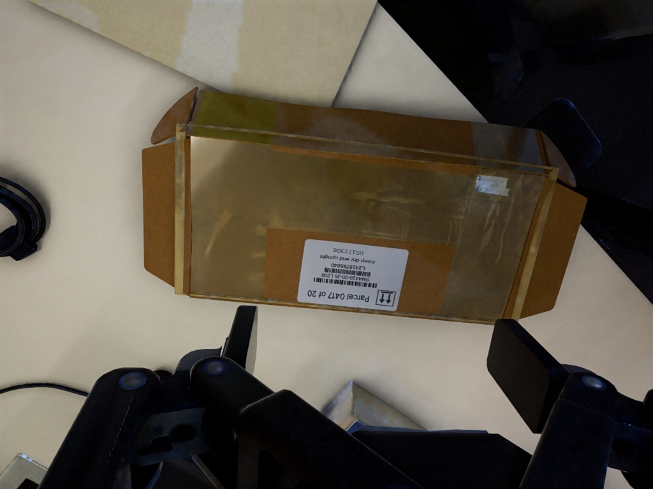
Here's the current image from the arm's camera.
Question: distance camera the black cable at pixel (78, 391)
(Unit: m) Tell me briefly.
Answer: Estimated at 0.391 m.

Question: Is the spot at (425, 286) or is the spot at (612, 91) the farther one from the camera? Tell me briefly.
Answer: The spot at (612, 91), by depth.

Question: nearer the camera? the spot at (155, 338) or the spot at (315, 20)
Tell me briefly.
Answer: The closer one is the spot at (315, 20).

